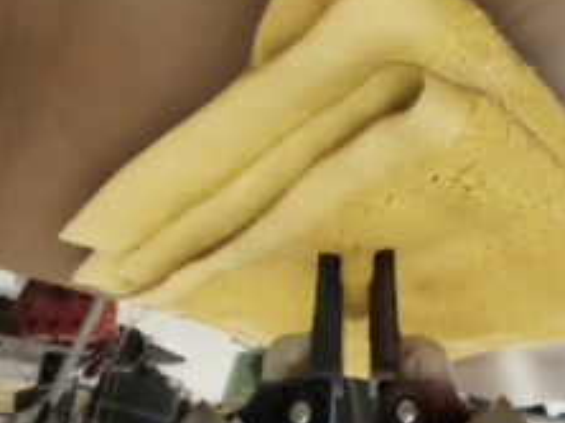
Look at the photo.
distance from the yellow towel at pixel x=319, y=100 to point x=510, y=72 is roughly 4.2 centimetres
The depth of point x=510, y=72 is 7.0 centimetres.
Between the yellow towel at pixel x=319, y=100 and point x=428, y=258, the one that lies farther from the camera is point x=428, y=258.
The camera is separated from point x=199, y=85 by 10.0 centimetres.
